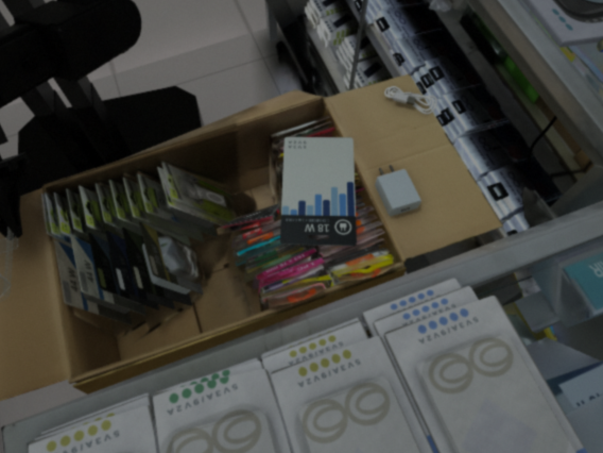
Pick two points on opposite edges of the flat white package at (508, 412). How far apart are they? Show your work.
Physical span ≈ 12.0 cm
Endpoints: (435, 447), (551, 392)
Apparent span = √((551 - 435)² + (447 - 392)²) = 128 px
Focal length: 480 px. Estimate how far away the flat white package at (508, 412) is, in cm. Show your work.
Depth = focal length · physical span / apparent span = 480 · 12.0 / 128 = 45.0 cm
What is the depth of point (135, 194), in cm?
78.0
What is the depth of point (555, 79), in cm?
60.8
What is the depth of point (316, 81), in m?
1.65
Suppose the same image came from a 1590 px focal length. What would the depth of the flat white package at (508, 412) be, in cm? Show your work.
Depth = focal length · physical span / apparent span = 1590 · 12.0 / 128 = 149.1 cm
